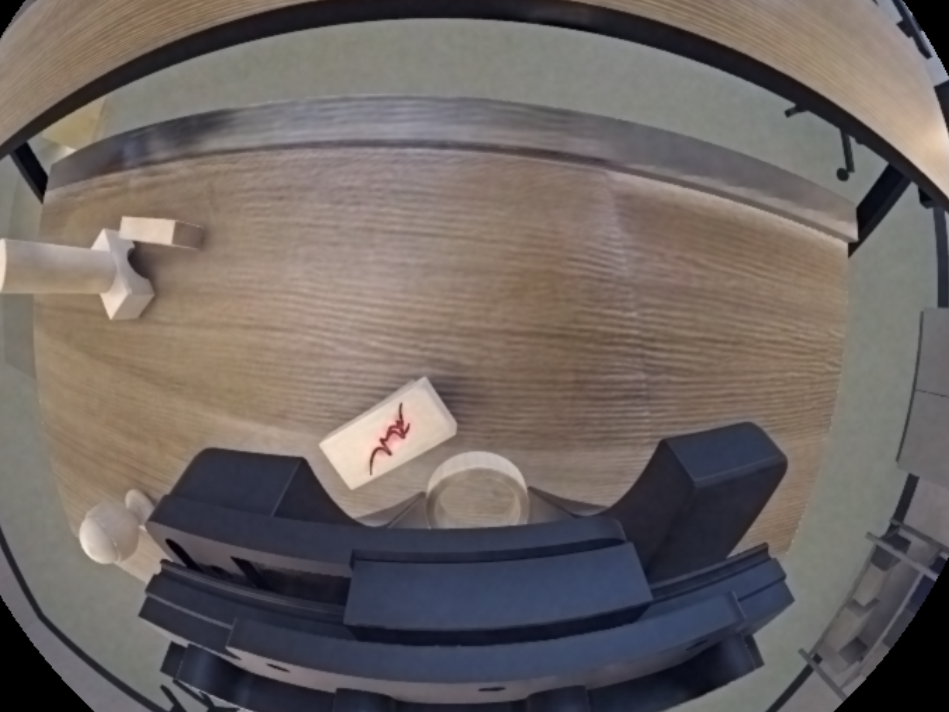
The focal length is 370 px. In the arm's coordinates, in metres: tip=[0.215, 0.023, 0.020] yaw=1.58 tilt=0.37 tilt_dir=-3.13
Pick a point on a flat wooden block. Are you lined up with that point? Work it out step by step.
Flat wooden block: pixel (386, 422)
Going straight down, the gripper lands at: (471, 443)
Gap right in the picture ≈ -0.038 m
Gap up in the picture ≈ 0.029 m
Picture right, in the arm's axes = (cos(yaw), sin(yaw)) = (cos(1.58), sin(1.58)) = (-0.009, 1.000)
Picture up, in the arm's axes = (-sin(yaw), cos(yaw)) = (-1.000, -0.009)
Move = gap right × picture right + gap up × picture up = -0.038 × (-0.009, 1.000) + 0.029 × (-1.000, -0.009) = (-0.029, -0.038) m
New position = tip + move = (0.215, 0.023) + (-0.029, -0.038) = (0.186, -0.015) m
Distance to move = √((-0.029)² + (-0.038)²) = 0.048 m
Lined up (within 0.02 m)? 0.048 ≥ 0.02, so no
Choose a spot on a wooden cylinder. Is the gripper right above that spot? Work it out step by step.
Wooden cylinder: pixel (76, 274)
Going straight down, the gripper lands at: (471, 443)
Gap right in the picture ≈ -0.238 m
Gap up in the picture ≈ 0.113 m
Picture right, in the arm's axes = (cos(yaw), sin(yaw)) = (cos(1.58), sin(1.58)) = (-0.009, 1.000)
Picture up, in the arm's axes = (-sin(yaw), cos(yaw)) = (-1.000, -0.009)
Move = gap right × picture right + gap up × picture up = -0.238 × (-0.009, 1.000) + 0.113 × (-1.000, -0.009) = (-0.111, -0.239) m
New position = tip + move = (0.215, 0.023) + (-0.111, -0.239) = (0.104, -0.216) m
Distance to move = √((-0.111)² + (-0.239)²) = 0.264 m
Lined up (within 0.02 m)? 0.264 ≥ 0.02, so no
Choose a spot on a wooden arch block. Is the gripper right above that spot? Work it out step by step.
Wooden arch block: pixel (133, 302)
Going straight down, the gripper lands at: (471, 443)
Gap right in the picture ≈ -0.229 m
Gap up in the picture ≈ 0.094 m
Picture right, in the arm's axes = (cos(yaw), sin(yaw)) = (cos(1.58), sin(1.58)) = (-0.009, 1.000)
Picture up, in the arm's axes = (-sin(yaw), cos(yaw)) = (-1.000, -0.009)
Move = gap right × picture right + gap up × picture up = -0.229 × (-0.009, 1.000) + 0.094 × (-1.000, -0.009) = (-0.092, -0.230) m
New position = tip + move = (0.215, 0.023) + (-0.092, -0.230) = (0.123, -0.207) m
Distance to move = √((-0.092)² + (-0.230)²) = 0.248 m
Lined up (within 0.02 m)? 0.248 ≥ 0.02, so no
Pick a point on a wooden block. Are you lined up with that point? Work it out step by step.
Wooden block: pixel (192, 236)
Going straight down, the gripper lands at: (471, 443)
Gap right in the picture ≈ -0.174 m
Gap up in the picture ≈ 0.134 m
Picture right, in the arm's axes = (cos(yaw), sin(yaw)) = (cos(1.58), sin(1.58)) = (-0.009, 1.000)
Picture up, in the arm's axes = (-sin(yaw), cos(yaw)) = (-1.000, -0.009)
Move = gap right × picture right + gap up × picture up = -0.174 × (-0.009, 1.000) + 0.134 × (-1.000, -0.009) = (-0.132, -0.175) m
New position = tip + move = (0.215, 0.023) + (-0.132, -0.175) = (0.083, -0.152) m
Distance to move = √((-0.132)² + (-0.175)²) = 0.219 m
Lined up (within 0.02 m)? 0.219 ≥ 0.02, so no
